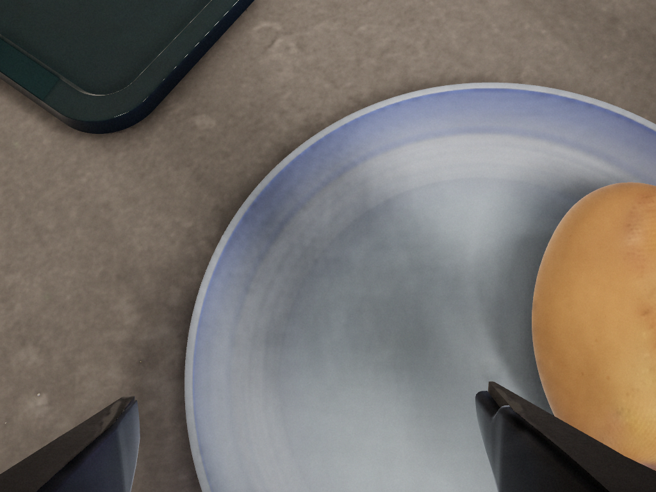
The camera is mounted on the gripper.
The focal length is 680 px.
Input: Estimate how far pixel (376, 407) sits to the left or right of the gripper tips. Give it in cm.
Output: 2.3 cm to the right.
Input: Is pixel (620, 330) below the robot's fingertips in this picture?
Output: Nope.
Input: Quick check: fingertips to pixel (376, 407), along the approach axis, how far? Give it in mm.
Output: Approx. 79 mm.
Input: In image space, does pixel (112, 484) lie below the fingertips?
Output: Yep.
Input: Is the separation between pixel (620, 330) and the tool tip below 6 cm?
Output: Nope.
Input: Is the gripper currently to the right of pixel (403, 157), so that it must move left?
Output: Nope.
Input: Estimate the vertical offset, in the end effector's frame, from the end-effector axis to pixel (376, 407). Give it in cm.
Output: 4.8 cm down.
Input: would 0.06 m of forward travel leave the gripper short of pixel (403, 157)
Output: Yep.
